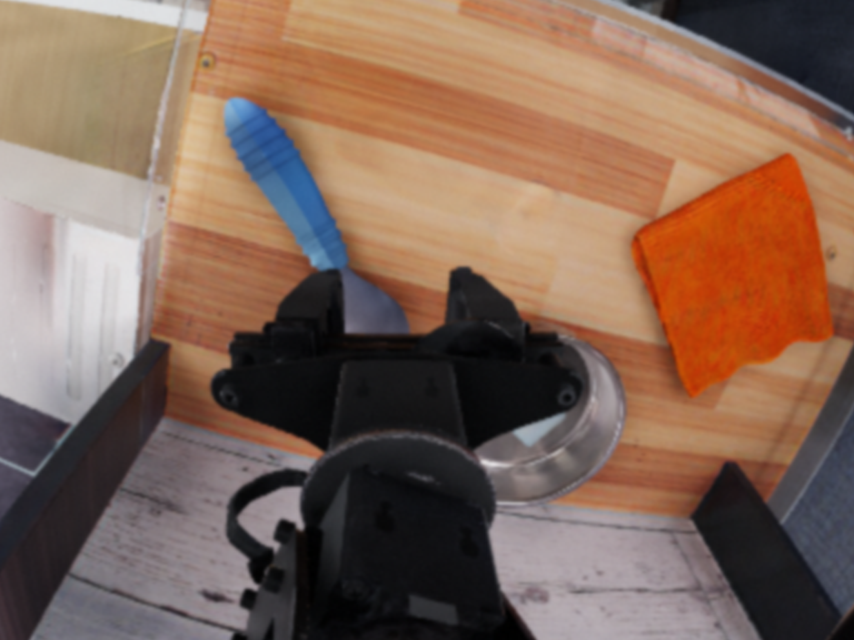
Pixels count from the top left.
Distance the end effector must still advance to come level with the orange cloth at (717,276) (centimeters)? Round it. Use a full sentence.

Along the tool axis, the orange cloth at (717,276) sits beyond the tool tip by 5 cm.

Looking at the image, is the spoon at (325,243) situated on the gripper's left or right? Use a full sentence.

The spoon at (325,243) is positioned to the gripper's left.

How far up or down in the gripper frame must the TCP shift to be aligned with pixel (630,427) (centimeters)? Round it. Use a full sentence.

The up/down offset of pixel (630,427) from the tool axis, in the tool frame, is 10 cm down.

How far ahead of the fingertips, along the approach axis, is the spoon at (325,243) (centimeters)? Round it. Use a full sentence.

Moving straight along its axis, the tool tip reaches the level of the spoon at (325,243) after 4 cm.

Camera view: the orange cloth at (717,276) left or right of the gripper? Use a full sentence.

Compared with the jaws, the orange cloth at (717,276) is off to the right.

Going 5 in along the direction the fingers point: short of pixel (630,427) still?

Nope

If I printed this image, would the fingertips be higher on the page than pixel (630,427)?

Yep.

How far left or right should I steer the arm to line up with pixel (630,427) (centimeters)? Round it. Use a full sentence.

The lateral shift required before the jaws line up with pixel (630,427) is 13 cm to the right.

